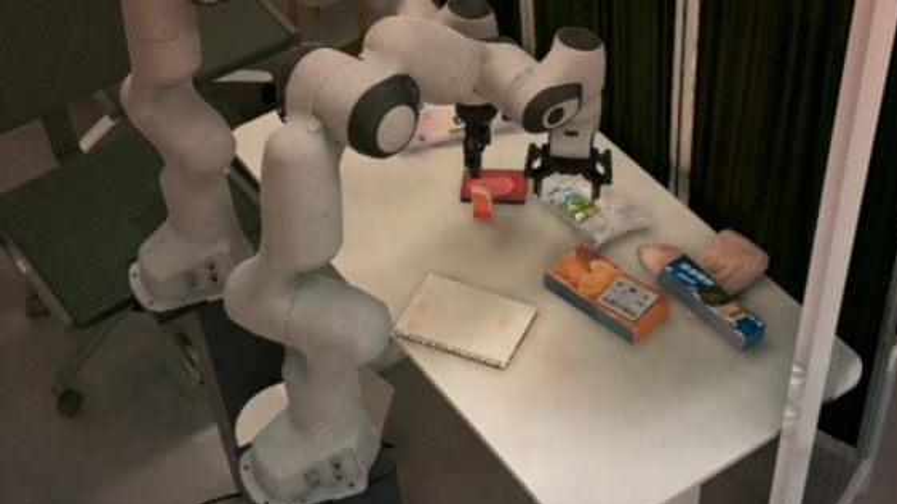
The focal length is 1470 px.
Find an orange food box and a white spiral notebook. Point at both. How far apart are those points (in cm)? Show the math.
Orange food box: at (592, 285), depth ≈ 253.1 cm
White spiral notebook: at (462, 319), depth ≈ 252.8 cm
Difference across the image ≈ 23.1 cm
Depth difference = 253.1 - 252.8 = 0.3 cm
Total distance = sqrt(difference across the image^2 + depth difference^2) = sqrt(23.1^2 + 0.3^2) = 23.1 cm
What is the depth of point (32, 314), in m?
3.538
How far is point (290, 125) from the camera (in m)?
1.938
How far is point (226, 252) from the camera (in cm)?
255.2
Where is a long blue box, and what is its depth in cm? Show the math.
Position in the image: (701, 292)
Edges: (666, 265), (757, 340)
Size in the image = sqrt((757 - 666)^2 + (340 - 265)^2) = 118 px
Physical size ≈ 21.1 cm
Distance from the camera = focal length * physical size / size in the image = 1470 * 21.1 / 118 = 262.9 cm
